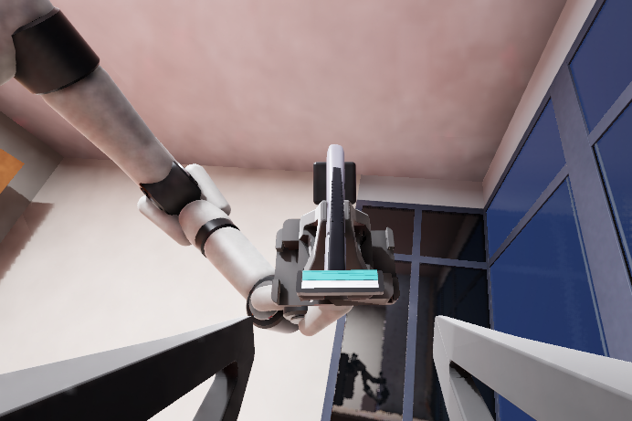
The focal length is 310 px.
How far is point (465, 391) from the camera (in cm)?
7.9
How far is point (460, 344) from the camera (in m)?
0.07
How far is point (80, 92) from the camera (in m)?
0.37
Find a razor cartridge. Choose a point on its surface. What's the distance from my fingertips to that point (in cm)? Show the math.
Where the fingertips would meet: pixel (344, 335), depth ~ 9.7 cm
Razor cartridge: pixel (319, 281), depth ~ 14.2 cm
Forward = object depth - fingertip depth = 14.2 - 9.7 = 4.5 cm
Right of the fingertips ~ -1.2 cm
Down from the fingertips ~ -0.8 cm
Total distance = sqrt(forward**2 + right**2 + down**2) = sqrt(4.5**2 + (-1.2)**2 + (-0.8)**2) = 4.7 cm
